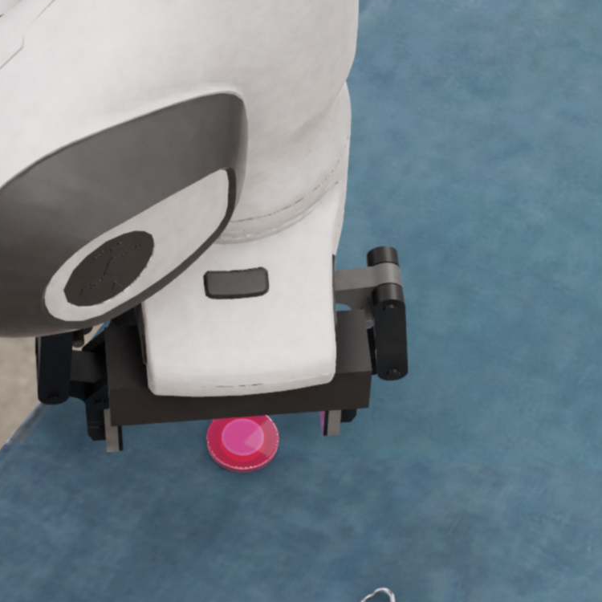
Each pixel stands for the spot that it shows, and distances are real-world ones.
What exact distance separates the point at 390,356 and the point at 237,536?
122 millimetres

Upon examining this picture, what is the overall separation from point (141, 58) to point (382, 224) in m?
0.41

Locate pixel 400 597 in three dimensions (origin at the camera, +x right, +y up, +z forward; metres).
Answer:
(0.041, -0.122, 1.097)

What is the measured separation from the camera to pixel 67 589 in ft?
3.59

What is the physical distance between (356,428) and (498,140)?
0.549 ft

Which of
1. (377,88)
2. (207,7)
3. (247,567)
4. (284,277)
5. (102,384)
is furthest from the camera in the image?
(377,88)

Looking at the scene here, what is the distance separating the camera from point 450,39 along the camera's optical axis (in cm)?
125.6

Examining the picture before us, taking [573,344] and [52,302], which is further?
[573,344]

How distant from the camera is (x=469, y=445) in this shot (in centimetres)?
113.7

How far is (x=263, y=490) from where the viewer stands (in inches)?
44.16

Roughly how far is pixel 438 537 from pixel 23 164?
383mm

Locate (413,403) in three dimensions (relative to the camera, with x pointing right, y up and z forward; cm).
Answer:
(4.8, -4.4, 114.8)

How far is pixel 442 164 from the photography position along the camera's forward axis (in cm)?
121.6

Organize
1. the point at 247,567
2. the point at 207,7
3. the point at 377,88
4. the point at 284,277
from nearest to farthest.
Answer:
the point at 207,7 → the point at 284,277 → the point at 247,567 → the point at 377,88

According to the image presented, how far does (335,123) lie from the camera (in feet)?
2.93

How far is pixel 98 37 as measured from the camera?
0.79 meters

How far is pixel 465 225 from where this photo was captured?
1199 millimetres

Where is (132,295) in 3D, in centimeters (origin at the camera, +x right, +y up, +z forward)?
(-5.3, 0.2, 83.6)

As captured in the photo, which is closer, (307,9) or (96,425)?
(307,9)

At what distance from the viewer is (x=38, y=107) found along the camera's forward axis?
2.585ft

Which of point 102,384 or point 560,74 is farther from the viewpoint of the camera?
point 560,74

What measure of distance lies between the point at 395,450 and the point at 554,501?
70 mm

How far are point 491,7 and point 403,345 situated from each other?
0.29 meters
